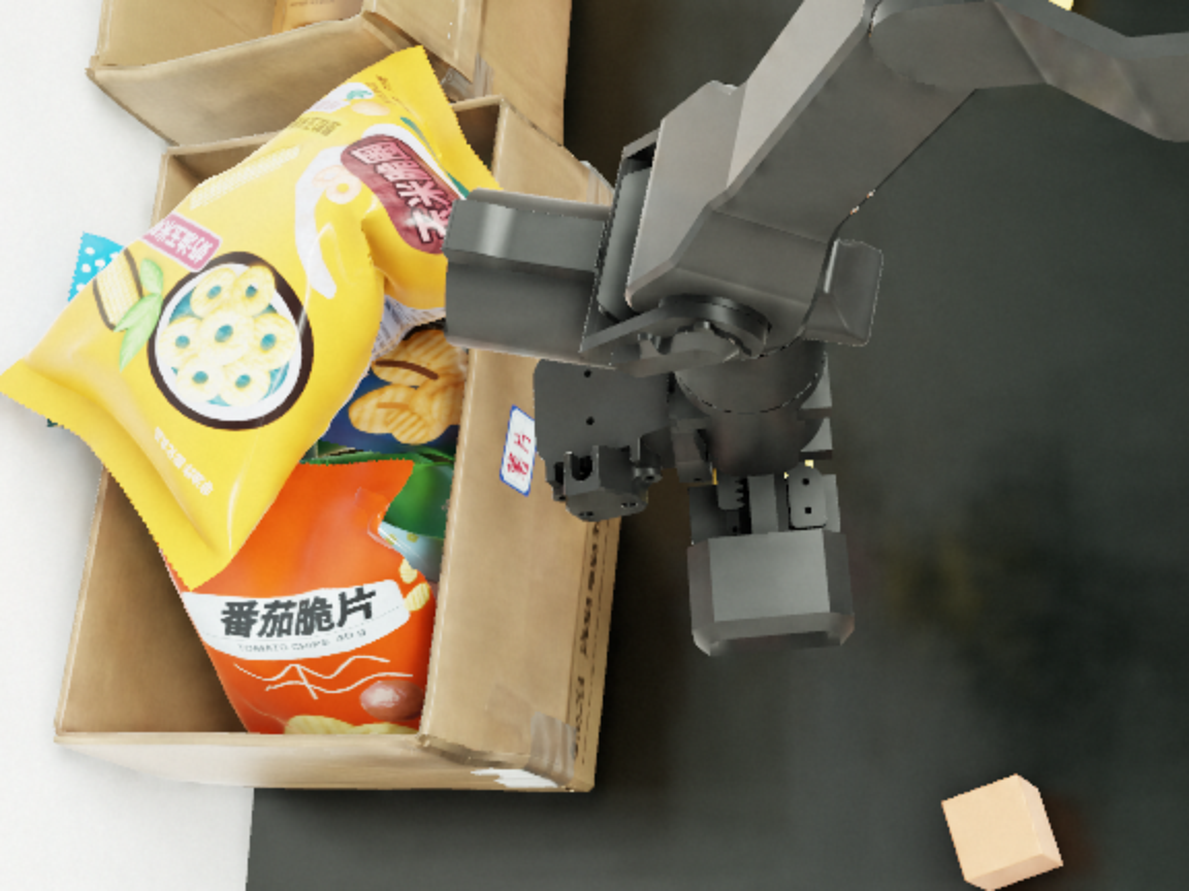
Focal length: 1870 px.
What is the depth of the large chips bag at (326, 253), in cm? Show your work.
Physical size ≈ 21.8 cm
Endpoints: (109, 471), (458, 122)
Size in the image = √((458 - 109)² + (471 - 122)²) = 494 px
Distance from the camera = focal length × physical size / size in the image = 1870 × 21.8 / 494 = 82.5 cm
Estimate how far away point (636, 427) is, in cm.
70.2
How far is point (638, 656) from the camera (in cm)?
90.9
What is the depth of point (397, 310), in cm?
84.3
